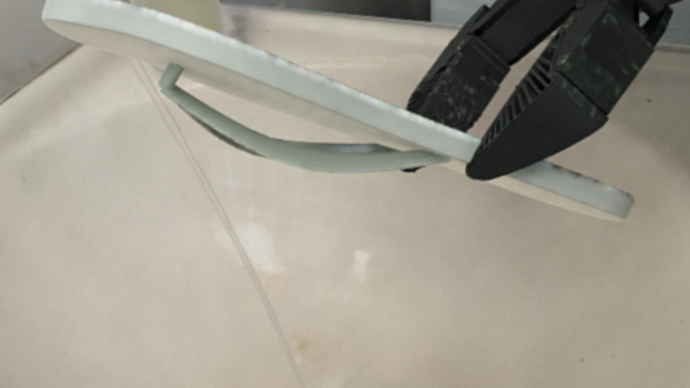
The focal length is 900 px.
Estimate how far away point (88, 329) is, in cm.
62.6
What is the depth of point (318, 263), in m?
0.652
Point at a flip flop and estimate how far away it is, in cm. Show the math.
Location: (425, 143)
Edge pixels: (42, 15), (416, 167)
Span in the image = sqrt((416 - 42)**2 + (167 - 15)**2) = 404 px
Real span ~ 15.7 cm
Depth = focal length * real span / span in the image = 900 * 15.7 / 404 = 35.0 cm
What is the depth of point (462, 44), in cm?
44.3
